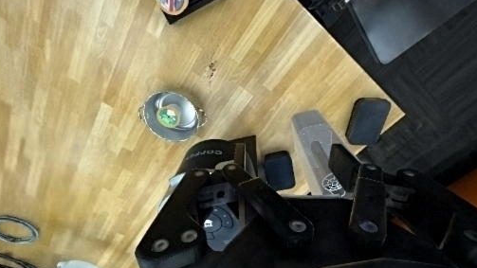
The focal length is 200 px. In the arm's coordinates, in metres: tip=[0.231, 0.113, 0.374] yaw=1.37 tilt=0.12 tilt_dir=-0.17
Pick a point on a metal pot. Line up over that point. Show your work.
Metal pot: at (149, 108)
Spot straight below the gripper: (263, 72)
Offset right in the image ≈ -0.260 m
Offset up in the image ≈ -0.070 m
Image right, in the arm's axes = (cos(yaw), sin(yaw)) = (cos(1.37), sin(1.37)) = (0.199, 0.980)
Image up, in the arm's axes = (-sin(yaw), cos(yaw)) = (-0.980, 0.199)
Move = offset right × image right + offset up × image up = -0.260 × (0.199, 0.980) + (-0.070) × (-0.980, 0.199) = (0.017, -0.269) m
Target = tip + move = (0.231, 0.113) + (0.017, -0.269) = (0.248, -0.156) m
Distance to move = √(0.017² + (-0.269)²) = 0.270 m
Lined up before the move (within 0.02 m)? 0.270 ≥ 0.02, so no
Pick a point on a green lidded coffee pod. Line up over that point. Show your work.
Green lidded coffee pod: at (165, 116)
Spot straight below the gripper: (263, 72)
Offset right in the image ≈ -0.222 m
Offset up in the image ≈ -0.083 m
Image right, in the arm's axes = (cos(yaw), sin(yaw)) = (cos(1.37), sin(1.37)) = (0.199, 0.980)
Image up, in the arm's axes = (-sin(yaw), cos(yaw)) = (-0.980, 0.199)
Move = offset right × image right + offset up × image up = -0.222 × (0.199, 0.980) + (-0.083) × (-0.980, 0.199) = (0.037, -0.234) m
Target = tip + move = (0.231, 0.113) + (0.037, -0.234) = (0.268, -0.121) m
Distance to move = √(0.037² + (-0.234)²) = 0.237 m
Lined up before the move (within 0.02 m)? 0.237 ≥ 0.02, so no
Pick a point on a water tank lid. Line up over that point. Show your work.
Water tank lid: at (369, 112)
Spot straight below the gripper: (263, 72)
Offset right in the image ≈ 0.251 m
Offset up in the image ≈ -0.084 m
Image right, in the arm's axes = (cos(yaw), sin(yaw)) = (cos(1.37), sin(1.37)) = (0.199, 0.980)
Image up, in the arm's axes = (-sin(yaw), cos(yaw)) = (-0.980, 0.199)
Move = offset right × image right + offset up × image up = 0.251 × (0.199, 0.980) + (-0.084) × (-0.980, 0.199) = (0.132, 0.229) m
Target = tip + move = (0.231, 0.113) + (0.132, 0.229) = (0.363, 0.342) m
Distance to move = √(0.132² + 0.229²) = 0.264 m
Lined up before the move (within 0.02 m)? 0.264 ≥ 0.02, so no
